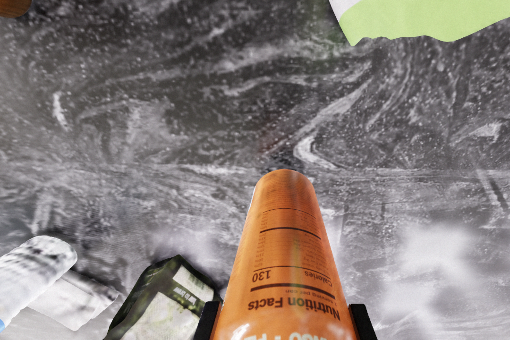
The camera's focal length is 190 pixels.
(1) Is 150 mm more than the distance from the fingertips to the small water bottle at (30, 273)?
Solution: No
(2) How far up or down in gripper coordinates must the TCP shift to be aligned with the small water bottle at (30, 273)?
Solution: 104 mm down
